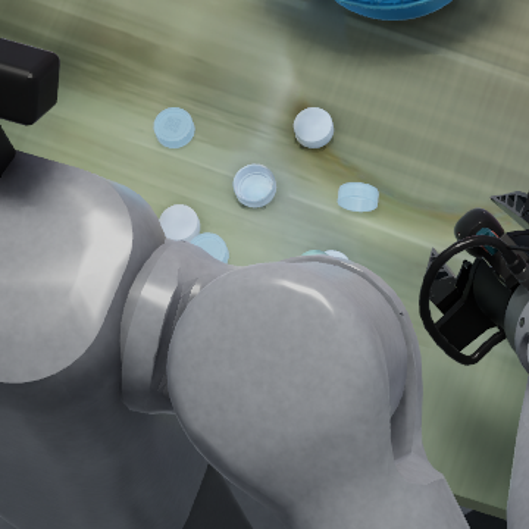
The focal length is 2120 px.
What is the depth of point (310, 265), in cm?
113.9
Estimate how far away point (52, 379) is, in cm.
109.4
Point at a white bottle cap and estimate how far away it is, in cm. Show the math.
Position in the image: (313, 127)
Endpoints: (313, 107), (313, 148)
Apparent span = 148 - 107 = 41 px
Actual span: about 3.4 cm
Distance from the camera = focal length * actual span / apparent span = 2120 * 3.4 / 41 = 175.8 cm
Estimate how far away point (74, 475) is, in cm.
121.8
